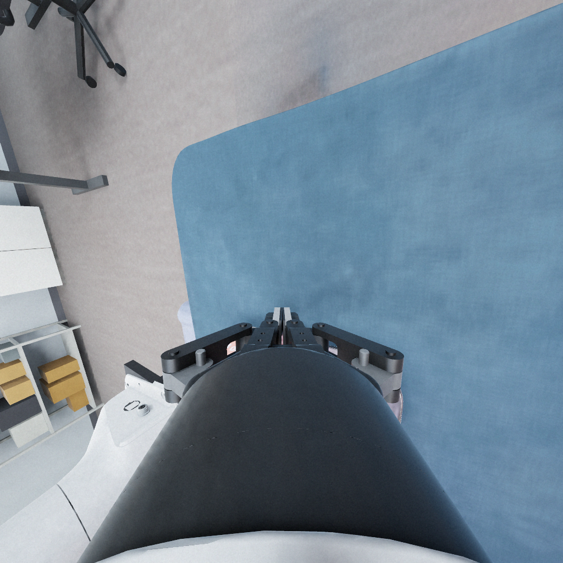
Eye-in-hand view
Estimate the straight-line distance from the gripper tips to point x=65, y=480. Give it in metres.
0.348 metres, roughly.
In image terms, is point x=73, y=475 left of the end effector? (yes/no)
yes
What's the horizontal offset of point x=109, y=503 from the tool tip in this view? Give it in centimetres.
Close to 20.6 centimetres left.
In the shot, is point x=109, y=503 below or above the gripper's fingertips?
Point x=109, y=503 appears below the gripper's fingertips in the shot.
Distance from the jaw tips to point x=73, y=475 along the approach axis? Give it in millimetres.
Approximately 39 millimetres.
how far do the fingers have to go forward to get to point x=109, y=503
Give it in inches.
It's 0.9 inches.
